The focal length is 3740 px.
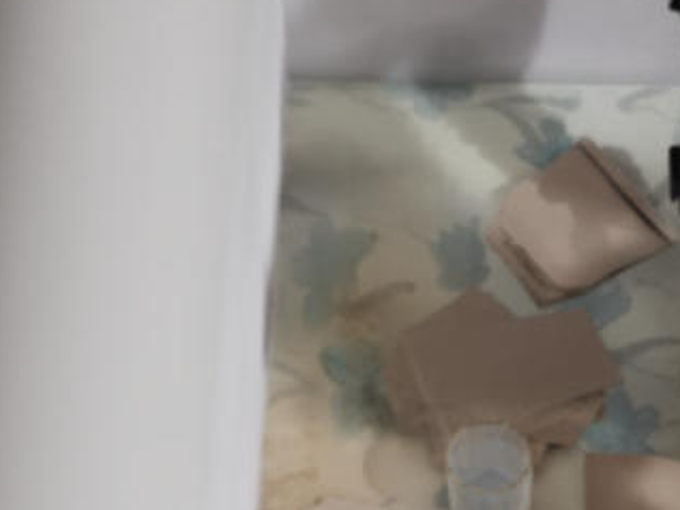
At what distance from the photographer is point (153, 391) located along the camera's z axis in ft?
9.427

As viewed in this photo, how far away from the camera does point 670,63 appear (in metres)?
4.140

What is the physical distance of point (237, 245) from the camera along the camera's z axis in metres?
3.584

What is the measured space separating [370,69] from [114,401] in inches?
62.63

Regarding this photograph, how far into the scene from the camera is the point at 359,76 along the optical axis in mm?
4186

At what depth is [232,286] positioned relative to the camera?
11.631ft

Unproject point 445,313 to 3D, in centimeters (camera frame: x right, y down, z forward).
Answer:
(11.2, 6.3, 399.5)

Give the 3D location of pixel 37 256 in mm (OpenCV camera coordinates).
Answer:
(-180, 1, 2229)

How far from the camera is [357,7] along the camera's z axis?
4089mm

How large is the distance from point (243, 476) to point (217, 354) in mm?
327

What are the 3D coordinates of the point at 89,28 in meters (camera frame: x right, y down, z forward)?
(-0.164, -0.148, 2.450)

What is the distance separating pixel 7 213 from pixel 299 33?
2.040 meters

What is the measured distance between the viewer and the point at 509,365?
3949mm

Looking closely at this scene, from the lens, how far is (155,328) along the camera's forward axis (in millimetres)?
2881

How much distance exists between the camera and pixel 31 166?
86.46 inches
